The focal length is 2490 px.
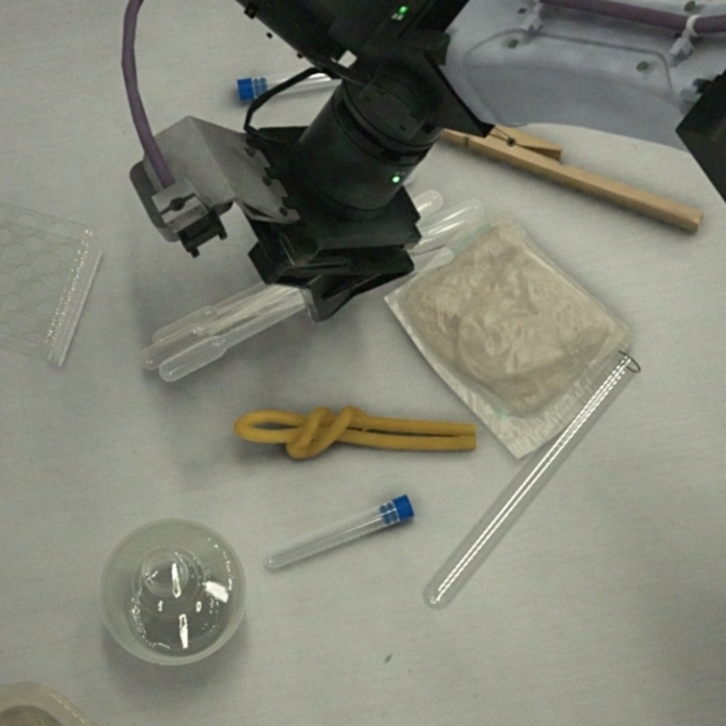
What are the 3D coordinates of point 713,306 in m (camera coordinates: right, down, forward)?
(0.196, -0.031, 1.394)

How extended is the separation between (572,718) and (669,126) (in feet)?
1.334

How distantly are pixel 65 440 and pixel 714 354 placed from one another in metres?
0.364

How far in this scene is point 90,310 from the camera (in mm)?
1405

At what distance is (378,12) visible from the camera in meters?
1.202

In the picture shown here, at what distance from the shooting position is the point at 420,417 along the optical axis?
4.523 feet

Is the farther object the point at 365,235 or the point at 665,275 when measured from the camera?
the point at 665,275

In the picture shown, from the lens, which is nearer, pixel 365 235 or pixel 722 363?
pixel 365 235

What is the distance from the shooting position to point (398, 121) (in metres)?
1.174

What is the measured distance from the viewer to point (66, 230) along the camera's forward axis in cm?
142.2

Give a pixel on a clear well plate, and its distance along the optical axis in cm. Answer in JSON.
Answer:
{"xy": [36, 303], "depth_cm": 137.0}

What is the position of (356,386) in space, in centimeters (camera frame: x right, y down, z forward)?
(-0.3, 1.3, 138.6)

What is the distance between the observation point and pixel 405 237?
1306 mm

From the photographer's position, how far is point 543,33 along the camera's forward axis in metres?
1.083

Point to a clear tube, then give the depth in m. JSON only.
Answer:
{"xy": [617, 371], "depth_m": 1.364}

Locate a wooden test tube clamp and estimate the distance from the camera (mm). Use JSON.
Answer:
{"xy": [514, 147], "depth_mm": 1415}

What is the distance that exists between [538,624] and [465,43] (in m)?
0.366

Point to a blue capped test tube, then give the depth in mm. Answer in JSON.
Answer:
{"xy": [284, 554], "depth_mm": 1344}

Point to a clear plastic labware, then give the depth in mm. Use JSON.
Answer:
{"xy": [265, 302], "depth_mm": 1375}

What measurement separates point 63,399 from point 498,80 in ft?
1.275

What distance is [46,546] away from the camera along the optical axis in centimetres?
136.1
